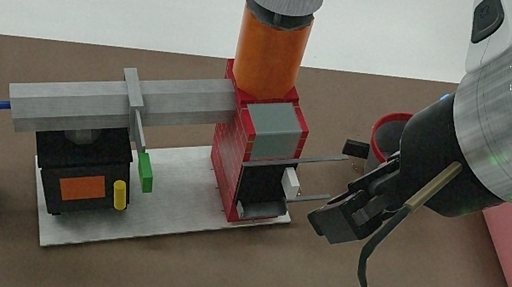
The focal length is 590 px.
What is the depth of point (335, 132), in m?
1.060
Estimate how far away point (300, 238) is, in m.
0.912
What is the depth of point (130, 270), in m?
0.823
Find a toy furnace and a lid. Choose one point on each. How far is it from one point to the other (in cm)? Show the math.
Toy furnace: pixel (88, 130), depth ≈ 76.1 cm
Lid: pixel (295, 0), depth ≈ 66.7 cm
Offset in the image plane ≈ 29.1 cm
Depth offset = 76.1 - 66.7 = 9.4 cm
Total distance = sqrt(offset in the image plane^2 + depth offset^2) = sqrt(29.1^2 + 9.4^2) = 30.6 cm
